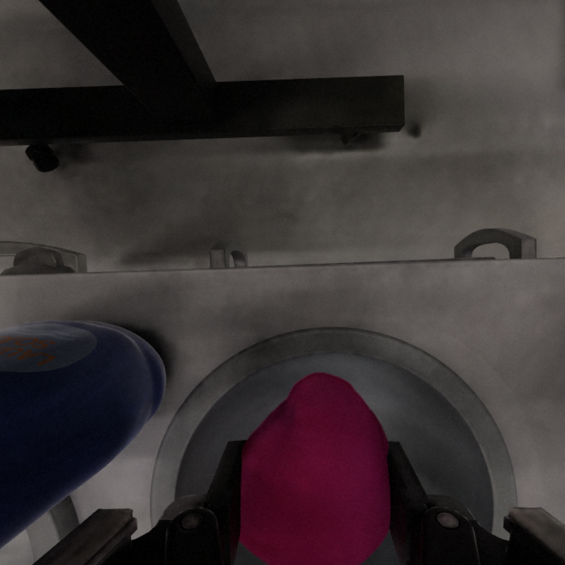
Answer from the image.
Check: the beetroot plushy @ (311, 503) nearer than 20 cm to camera? Return a boolean.
True
Length of the straight line joining point (204, 430) and the beetroot plushy @ (311, 503)? Round it.
Roughly 9 cm.
Point (264, 276): less than 13 cm from camera? Return a boolean.
False
Pick the farther one: point (204, 430) or point (455, 320).
Point (204, 430).
If I'm looking through this camera, how far away is point (417, 362)? Round it.
Roughly 15 cm.
What's the depth of point (303, 372) in this frame? Round it.
Roughly 21 cm.
Estimate depth: point (450, 441). Round it.
Roughly 18 cm.
Between point (417, 362) and point (264, 276), what's the distance? Round it.
Roughly 8 cm.
